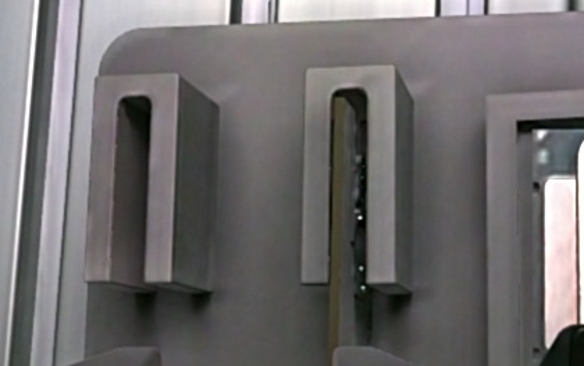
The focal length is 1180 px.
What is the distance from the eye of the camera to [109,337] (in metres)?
0.216

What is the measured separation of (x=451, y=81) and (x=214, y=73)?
44 mm

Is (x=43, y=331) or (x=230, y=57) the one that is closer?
(x=230, y=57)

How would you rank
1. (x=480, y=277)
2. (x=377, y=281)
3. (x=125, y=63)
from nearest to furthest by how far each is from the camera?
(x=377, y=281)
(x=480, y=277)
(x=125, y=63)

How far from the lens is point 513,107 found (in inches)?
7.63

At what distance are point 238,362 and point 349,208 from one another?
41mm

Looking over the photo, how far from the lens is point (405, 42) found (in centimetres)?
21.3

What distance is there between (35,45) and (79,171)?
0.092ft

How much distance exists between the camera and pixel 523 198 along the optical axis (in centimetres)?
19.5

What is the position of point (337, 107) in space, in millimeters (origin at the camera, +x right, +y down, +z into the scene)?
(7, -12, 183)

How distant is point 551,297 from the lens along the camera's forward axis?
0.615 ft

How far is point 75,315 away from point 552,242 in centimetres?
9.2

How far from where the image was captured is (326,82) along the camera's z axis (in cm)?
18.9

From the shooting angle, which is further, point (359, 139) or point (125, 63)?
point (125, 63)

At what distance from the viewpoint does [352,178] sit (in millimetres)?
189

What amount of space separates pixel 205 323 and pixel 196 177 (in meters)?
0.027

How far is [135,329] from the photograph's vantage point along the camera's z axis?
0.215 meters

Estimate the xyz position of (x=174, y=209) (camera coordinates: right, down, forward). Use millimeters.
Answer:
(-19, 4, 192)

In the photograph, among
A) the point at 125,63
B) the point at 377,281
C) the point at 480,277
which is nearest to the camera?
the point at 377,281

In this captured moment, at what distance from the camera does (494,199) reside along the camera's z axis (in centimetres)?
19.2

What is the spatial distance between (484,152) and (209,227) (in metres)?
0.050

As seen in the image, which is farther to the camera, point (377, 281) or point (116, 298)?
point (116, 298)

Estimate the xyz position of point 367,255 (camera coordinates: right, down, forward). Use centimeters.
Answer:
(1.2, 1.1, 18.3)
